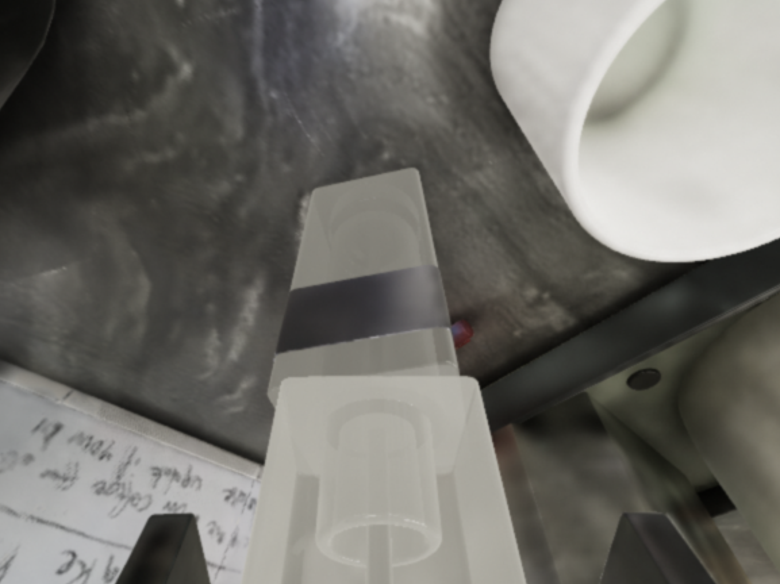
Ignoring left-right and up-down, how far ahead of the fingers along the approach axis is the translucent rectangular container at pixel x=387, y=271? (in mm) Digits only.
58
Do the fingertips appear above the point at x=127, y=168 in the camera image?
no
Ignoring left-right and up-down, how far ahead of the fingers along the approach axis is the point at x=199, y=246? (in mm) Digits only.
133
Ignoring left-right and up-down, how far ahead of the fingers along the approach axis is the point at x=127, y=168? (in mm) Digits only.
122
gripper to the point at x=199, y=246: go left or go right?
left
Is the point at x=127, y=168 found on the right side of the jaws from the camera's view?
no
